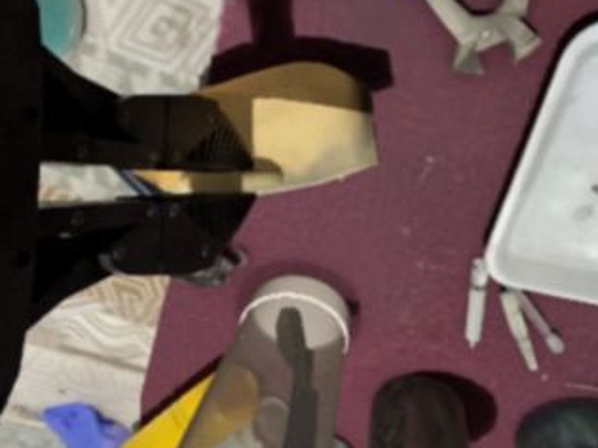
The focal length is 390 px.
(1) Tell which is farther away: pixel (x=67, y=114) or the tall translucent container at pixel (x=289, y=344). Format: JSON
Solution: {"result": "tall translucent container at pixel (x=289, y=344)"}
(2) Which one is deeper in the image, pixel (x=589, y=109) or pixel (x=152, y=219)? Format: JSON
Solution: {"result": "pixel (x=589, y=109)"}
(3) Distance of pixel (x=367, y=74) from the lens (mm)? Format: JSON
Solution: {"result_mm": 258}
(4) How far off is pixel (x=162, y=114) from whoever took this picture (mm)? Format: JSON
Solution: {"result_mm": 134}
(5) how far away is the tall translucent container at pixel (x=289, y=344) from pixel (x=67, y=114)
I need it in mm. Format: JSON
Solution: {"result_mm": 235}
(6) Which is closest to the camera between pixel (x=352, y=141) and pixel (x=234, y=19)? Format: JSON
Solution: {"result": "pixel (x=352, y=141)"}
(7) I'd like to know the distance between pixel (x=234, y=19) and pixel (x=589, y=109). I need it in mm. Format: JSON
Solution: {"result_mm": 257}
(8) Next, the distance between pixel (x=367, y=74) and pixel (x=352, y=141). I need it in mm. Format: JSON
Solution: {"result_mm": 97}
